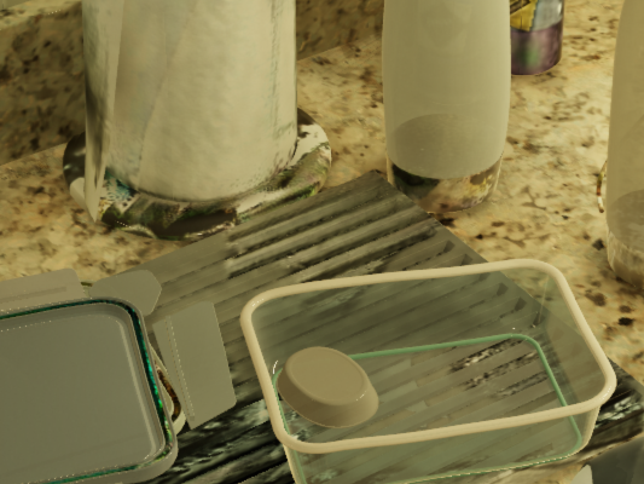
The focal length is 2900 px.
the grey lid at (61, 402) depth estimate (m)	1.8
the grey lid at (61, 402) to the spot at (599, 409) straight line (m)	0.3
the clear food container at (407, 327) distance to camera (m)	1.8
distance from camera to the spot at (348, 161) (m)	2.0
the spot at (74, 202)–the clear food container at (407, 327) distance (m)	0.3
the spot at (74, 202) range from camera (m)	2.0
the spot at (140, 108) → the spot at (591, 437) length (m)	0.4
